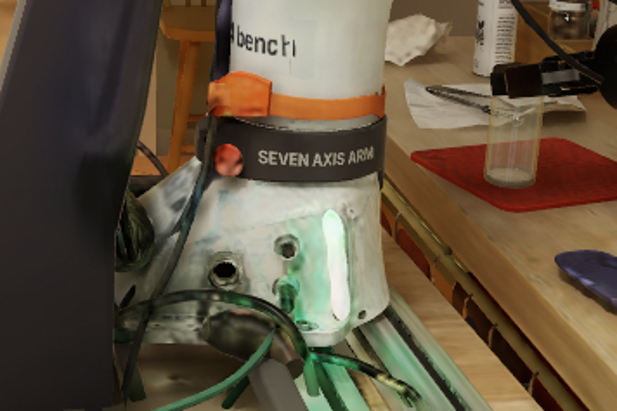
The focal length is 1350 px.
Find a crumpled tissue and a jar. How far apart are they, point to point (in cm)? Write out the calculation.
Crumpled tissue: pixel (425, 33), depth ~ 173.1 cm
Jar: pixel (506, 144), depth ~ 121.1 cm
Gap across the image ~ 16.8 cm
Depth gap = 173.1 - 121.1 = 52.0 cm
Straight-line distance = sqrt(gap across the image**2 + depth gap**2) = sqrt(16.8**2 + 52.0**2) = 54.6 cm
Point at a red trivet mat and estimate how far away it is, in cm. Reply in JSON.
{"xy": [579, 165], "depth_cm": 132.6}
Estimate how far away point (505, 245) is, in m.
1.111
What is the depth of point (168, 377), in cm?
94.7
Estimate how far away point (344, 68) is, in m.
0.904
